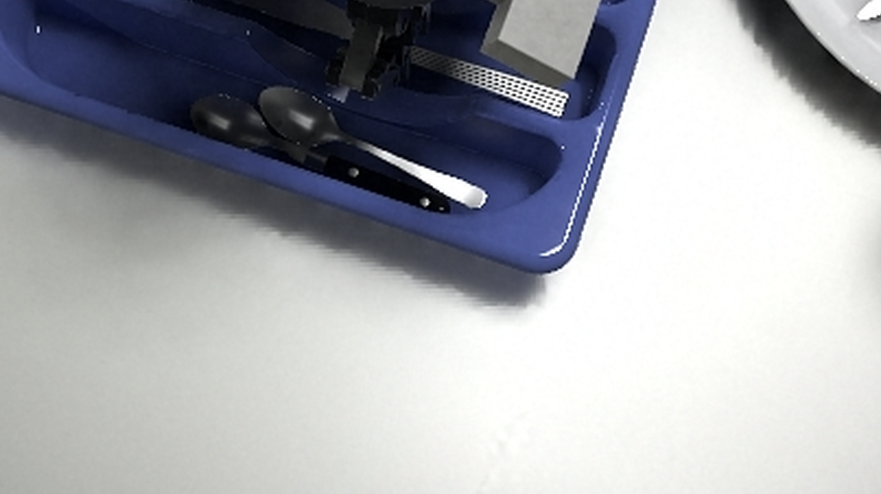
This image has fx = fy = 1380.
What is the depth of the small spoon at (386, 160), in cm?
72.9
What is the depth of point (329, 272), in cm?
70.9
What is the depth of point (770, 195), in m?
0.711
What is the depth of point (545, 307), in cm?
69.6
